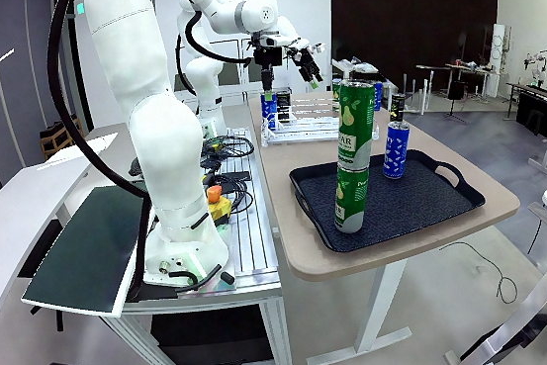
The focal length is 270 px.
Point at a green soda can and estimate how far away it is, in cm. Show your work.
Location: (354, 210)
Opposite edges: (336, 197), (365, 199)
Size in pixels = sqrt((365 - 336)^2 + (199 - 197)^2) = 29 px
Actual size ≈ 5.0 cm
Depth = focal length * actual size / size in pixels = 270 * 5.0 / 29 = 46.6 cm
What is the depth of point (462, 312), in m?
1.126
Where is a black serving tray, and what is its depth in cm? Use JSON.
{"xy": [392, 215], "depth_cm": 51.0}
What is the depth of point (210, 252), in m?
0.531
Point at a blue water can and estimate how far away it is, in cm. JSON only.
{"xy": [396, 148], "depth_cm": 58.9}
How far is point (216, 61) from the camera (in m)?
1.131
